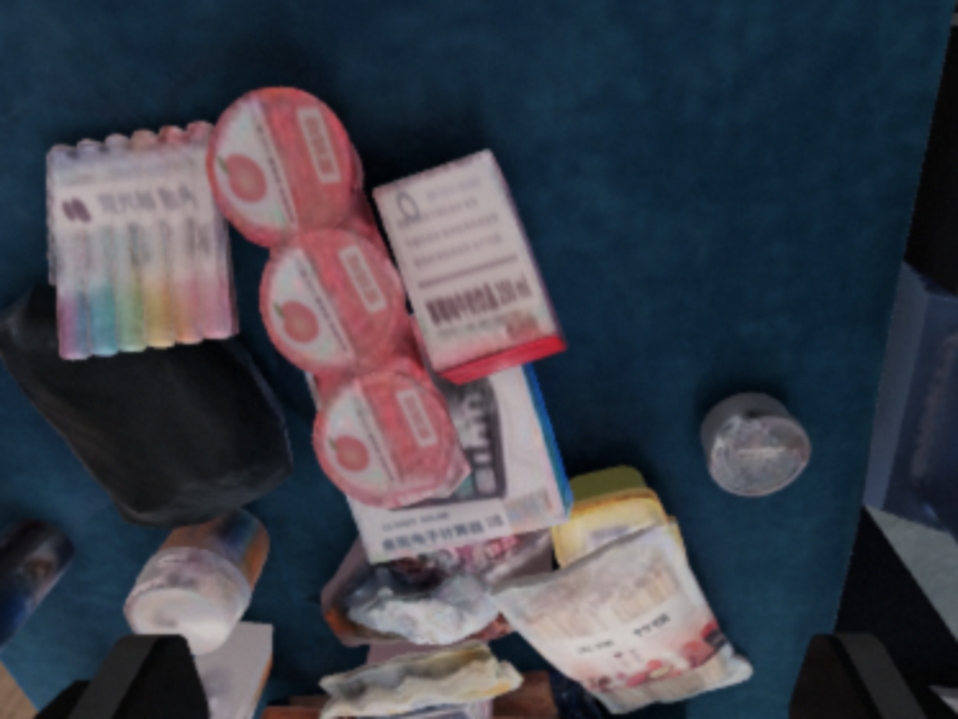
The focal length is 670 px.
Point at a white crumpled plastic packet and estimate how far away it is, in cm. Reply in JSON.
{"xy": [443, 625], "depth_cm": 45.2}
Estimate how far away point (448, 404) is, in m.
0.375
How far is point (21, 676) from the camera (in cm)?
58.8
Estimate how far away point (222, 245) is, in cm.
34.7
